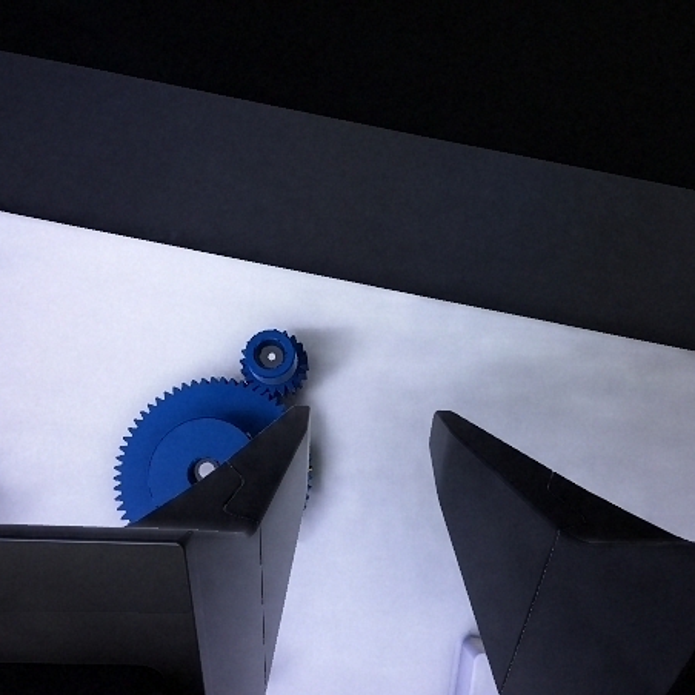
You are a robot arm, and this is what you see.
<question>i need the depth for the blue gear at (279,377)
Use cm. Roughly is fine.</question>
<answer>Approximately 14 centimeters.</answer>
<question>i need the depth for pixel (246,225)
Use cm. Roughly is fine.</question>
<answer>Approximately 18 centimeters.</answer>
<question>i need the depth for pixel (683,243)
Use cm. Roughly is fine.</question>
<answer>Approximately 18 centimeters.</answer>
<question>i need the depth for pixel (217,420)
Use cm. Roughly is fine.</question>
<answer>Approximately 13 centimeters.</answer>
<question>How far should you strafe to line up with pixel (683,243)? Use cm. Roughly is fine.</question>
<answer>Right by 13 centimeters.</answer>
<question>If the gripper were to line up with the blue gear at (279,377), would it shift left or right?</question>
<answer>Left.</answer>
